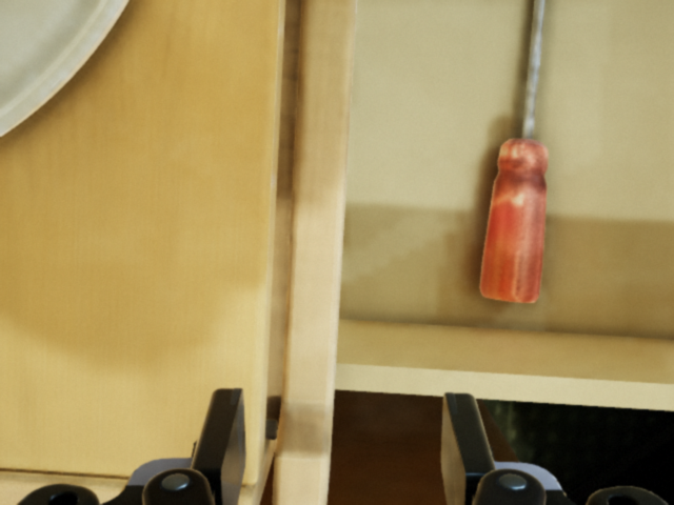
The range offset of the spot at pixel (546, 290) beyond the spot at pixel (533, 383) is 9.9 cm.
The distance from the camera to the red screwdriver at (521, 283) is 40.1 cm.
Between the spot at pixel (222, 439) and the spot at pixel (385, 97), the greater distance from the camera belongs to the spot at pixel (385, 97).
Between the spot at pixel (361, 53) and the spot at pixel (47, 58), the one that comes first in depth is the spot at pixel (47, 58).
